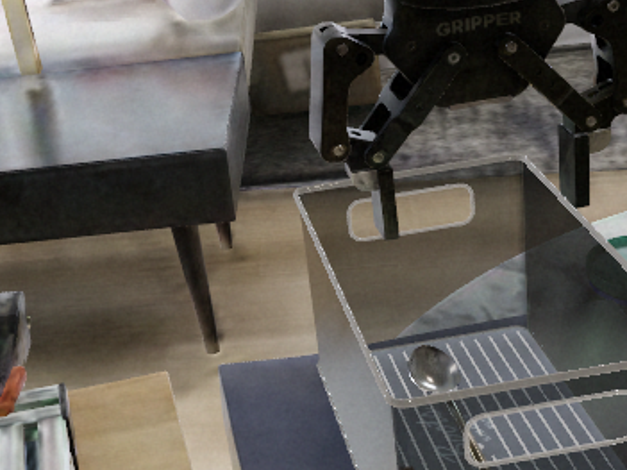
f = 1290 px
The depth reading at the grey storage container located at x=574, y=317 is 0.772 m.
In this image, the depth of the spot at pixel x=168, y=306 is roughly 2.582 m.
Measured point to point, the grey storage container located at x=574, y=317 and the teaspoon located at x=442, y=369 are 0.095 m apart.
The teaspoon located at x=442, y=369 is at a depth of 0.822 m.
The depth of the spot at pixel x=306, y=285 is 2.612 m.
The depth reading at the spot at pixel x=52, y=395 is 0.728 m.
